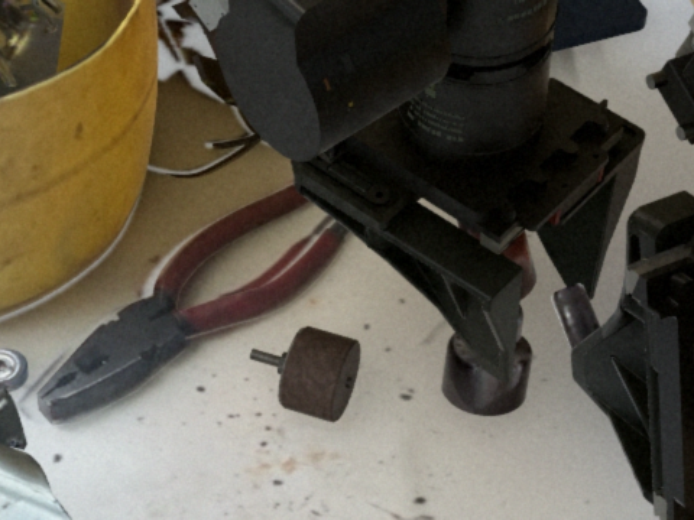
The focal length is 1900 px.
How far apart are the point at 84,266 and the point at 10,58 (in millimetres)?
105

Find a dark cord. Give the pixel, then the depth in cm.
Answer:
(256, 139), 94.3 cm

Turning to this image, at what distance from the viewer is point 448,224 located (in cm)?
73.7

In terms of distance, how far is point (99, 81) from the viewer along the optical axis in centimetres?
79.8

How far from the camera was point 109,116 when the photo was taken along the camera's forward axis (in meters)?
0.816

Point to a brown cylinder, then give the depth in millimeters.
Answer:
(308, 367), 802 millimeters

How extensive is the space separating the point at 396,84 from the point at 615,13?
1.340 ft

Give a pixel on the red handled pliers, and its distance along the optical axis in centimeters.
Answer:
(120, 343), 83.7 centimeters

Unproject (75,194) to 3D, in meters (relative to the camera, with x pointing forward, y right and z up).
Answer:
(0.826, -0.117, 0.029)

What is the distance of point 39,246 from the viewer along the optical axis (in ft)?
2.730

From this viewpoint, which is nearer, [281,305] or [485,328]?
[485,328]

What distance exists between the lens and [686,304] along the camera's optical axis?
520 mm

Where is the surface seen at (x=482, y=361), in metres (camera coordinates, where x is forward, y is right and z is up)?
(0.784, 0.056, -0.042)

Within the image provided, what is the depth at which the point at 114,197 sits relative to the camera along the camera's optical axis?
0.856m

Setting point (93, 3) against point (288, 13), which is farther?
point (93, 3)

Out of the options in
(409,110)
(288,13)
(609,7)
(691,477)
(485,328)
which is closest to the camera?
(691,477)

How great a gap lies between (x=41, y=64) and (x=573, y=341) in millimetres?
350

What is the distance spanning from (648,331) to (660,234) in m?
0.035

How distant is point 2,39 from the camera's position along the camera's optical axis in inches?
32.37

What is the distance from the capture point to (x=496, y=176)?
722mm
